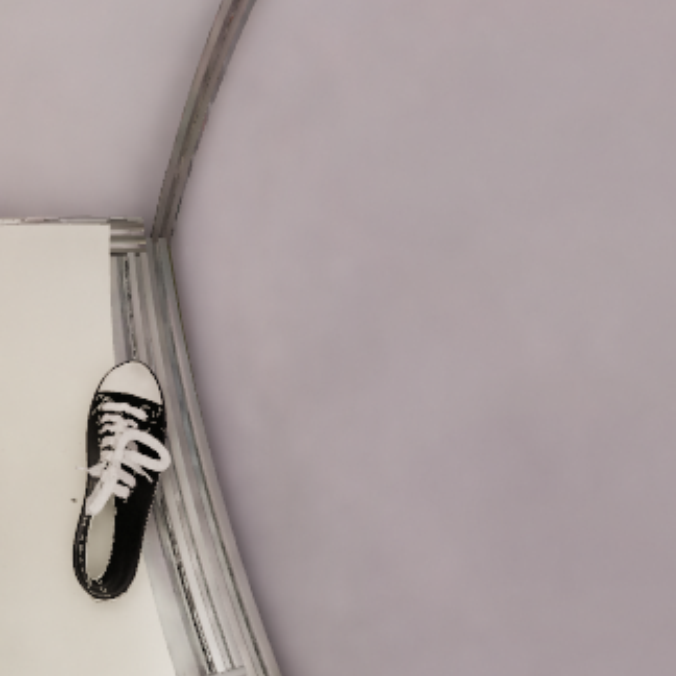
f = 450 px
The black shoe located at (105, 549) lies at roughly 14 inches from the camera.
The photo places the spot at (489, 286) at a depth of 8 inches.
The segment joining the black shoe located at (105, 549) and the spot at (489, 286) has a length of 15 inches.
